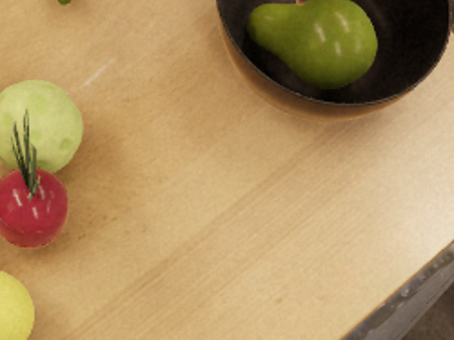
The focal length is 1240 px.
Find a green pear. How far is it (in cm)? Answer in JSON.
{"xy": [329, 33], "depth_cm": 86.2}
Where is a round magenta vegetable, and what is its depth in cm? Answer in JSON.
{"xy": [8, 231], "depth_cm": 81.6}
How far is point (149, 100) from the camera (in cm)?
90.3
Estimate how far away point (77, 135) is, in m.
0.837
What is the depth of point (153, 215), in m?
0.872
